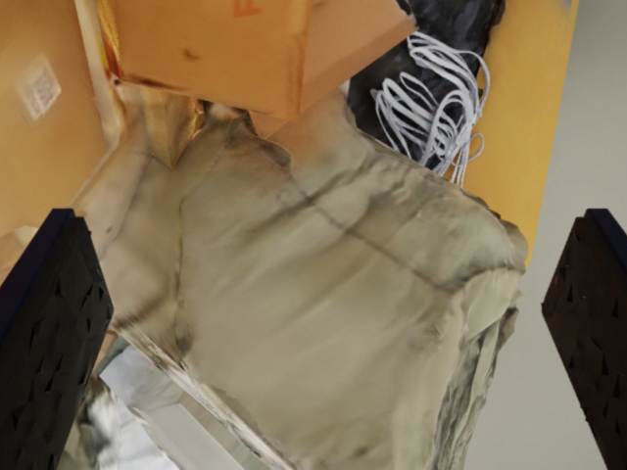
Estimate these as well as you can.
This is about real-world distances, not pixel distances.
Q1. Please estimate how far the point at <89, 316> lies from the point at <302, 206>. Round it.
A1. Around 26in.

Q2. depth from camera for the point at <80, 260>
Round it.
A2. Around 4in.

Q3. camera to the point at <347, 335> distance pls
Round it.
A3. Around 28in.

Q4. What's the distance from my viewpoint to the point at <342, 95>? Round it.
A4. Around 35in.

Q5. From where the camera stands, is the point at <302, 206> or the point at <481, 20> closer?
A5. The point at <302, 206>.

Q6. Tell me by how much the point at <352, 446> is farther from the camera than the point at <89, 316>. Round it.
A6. Around 24in.

